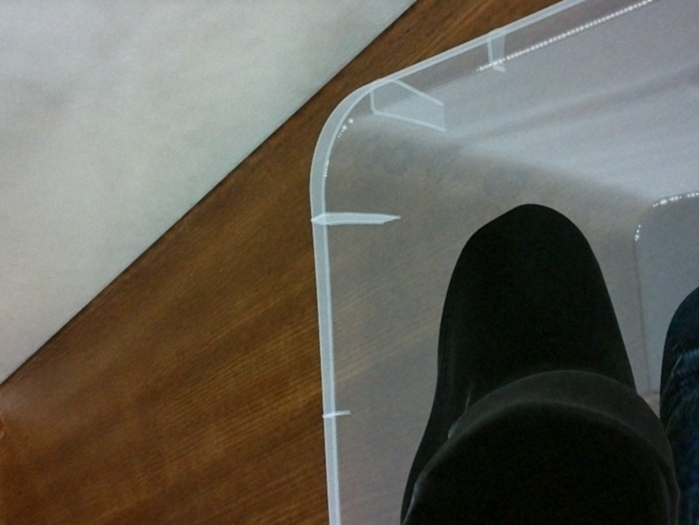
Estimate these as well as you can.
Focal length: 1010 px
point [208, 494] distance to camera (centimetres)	56.0
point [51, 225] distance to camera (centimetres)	57.5
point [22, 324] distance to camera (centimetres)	69.5
